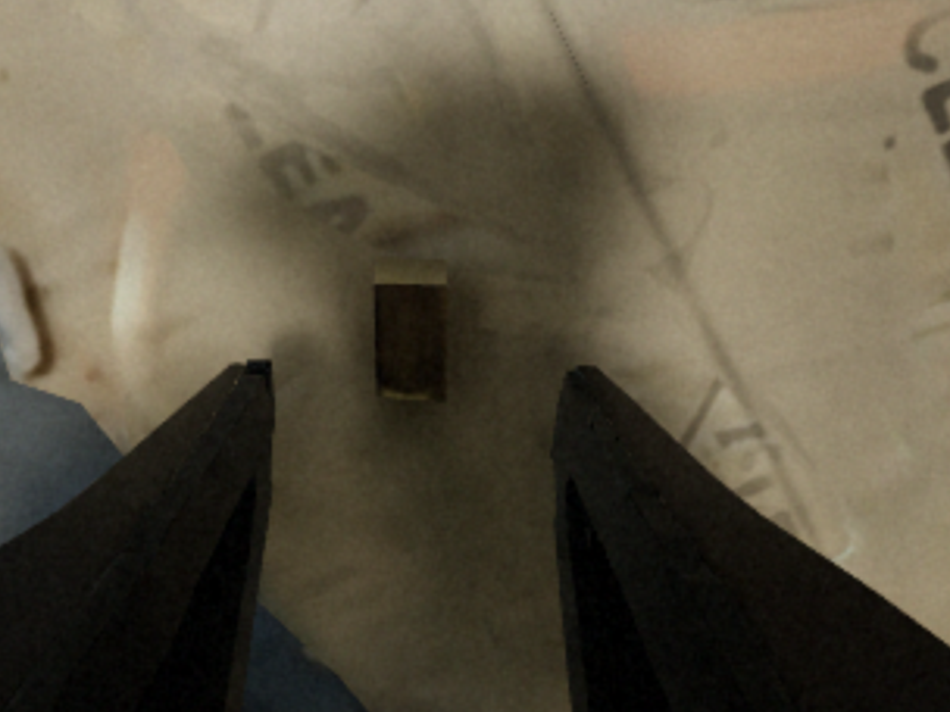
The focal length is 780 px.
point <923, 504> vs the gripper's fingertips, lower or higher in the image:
lower
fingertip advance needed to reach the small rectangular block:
15 millimeters
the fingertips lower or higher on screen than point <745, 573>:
higher
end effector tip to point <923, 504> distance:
100 millimeters
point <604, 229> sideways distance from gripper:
right by 29 millimeters
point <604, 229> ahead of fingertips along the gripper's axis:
29 millimeters
